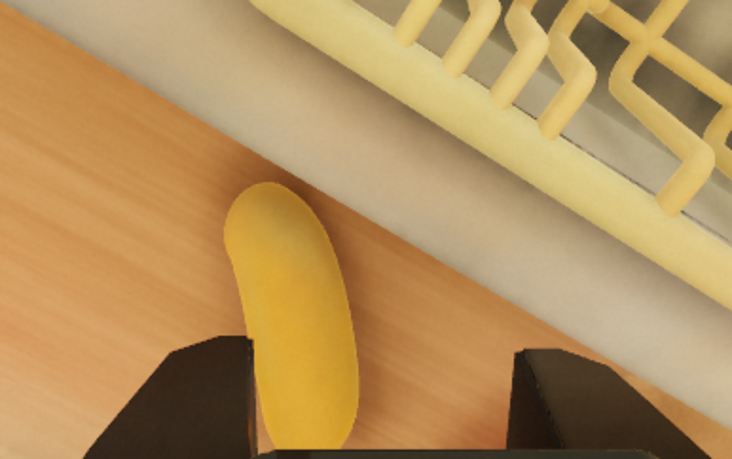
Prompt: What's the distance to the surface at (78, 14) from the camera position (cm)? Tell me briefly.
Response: Somewhere near 12.6cm.

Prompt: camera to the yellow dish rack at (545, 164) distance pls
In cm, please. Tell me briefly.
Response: 12.8cm or so.

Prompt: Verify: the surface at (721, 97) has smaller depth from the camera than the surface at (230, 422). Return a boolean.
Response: false

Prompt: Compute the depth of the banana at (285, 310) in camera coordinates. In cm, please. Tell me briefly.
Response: 20.4cm.

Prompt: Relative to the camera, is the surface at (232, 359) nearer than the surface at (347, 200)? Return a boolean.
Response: true

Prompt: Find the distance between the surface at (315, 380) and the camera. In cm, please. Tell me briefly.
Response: Its depth is about 21.1cm.

